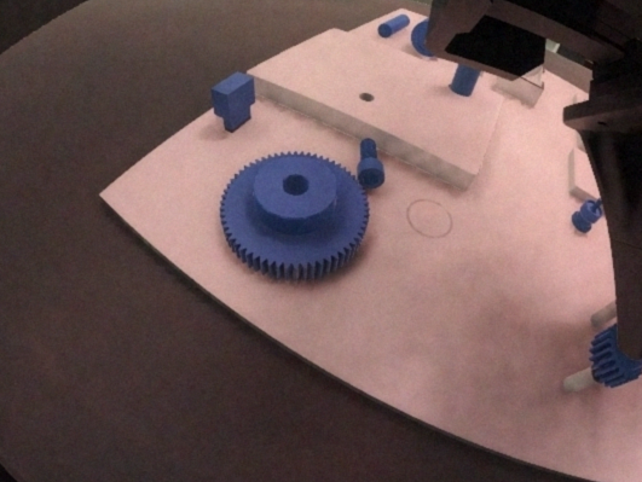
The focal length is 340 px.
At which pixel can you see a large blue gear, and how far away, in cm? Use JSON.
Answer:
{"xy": [285, 226], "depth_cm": 12.5}

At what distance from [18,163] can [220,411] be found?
0.207 metres

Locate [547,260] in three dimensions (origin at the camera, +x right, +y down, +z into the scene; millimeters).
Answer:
(111, 12, 141)

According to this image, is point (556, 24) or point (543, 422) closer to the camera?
point (556, 24)

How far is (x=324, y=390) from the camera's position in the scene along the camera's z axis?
0.114m

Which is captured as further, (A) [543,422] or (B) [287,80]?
(B) [287,80]

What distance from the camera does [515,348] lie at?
0.382 ft

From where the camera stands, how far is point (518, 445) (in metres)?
0.094

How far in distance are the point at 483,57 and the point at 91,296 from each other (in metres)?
0.172

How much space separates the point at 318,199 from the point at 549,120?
0.736 ft

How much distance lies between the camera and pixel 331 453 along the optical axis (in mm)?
101

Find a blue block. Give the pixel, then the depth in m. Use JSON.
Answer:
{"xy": [229, 104], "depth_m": 0.156}

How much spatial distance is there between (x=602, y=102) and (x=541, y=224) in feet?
0.359

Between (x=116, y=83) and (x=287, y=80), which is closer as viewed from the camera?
(x=287, y=80)

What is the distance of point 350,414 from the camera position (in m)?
0.109

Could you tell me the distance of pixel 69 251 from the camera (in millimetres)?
133

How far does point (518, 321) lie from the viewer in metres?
0.123

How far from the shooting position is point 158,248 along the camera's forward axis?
0.132 m

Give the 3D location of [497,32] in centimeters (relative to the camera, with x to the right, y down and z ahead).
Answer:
(5.1, -6.2, 7.6)
